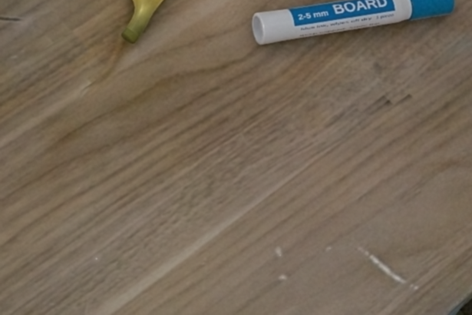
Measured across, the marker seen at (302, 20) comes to 17 mm.
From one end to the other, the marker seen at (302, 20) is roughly 94 mm.
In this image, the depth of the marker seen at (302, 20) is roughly 859 mm.
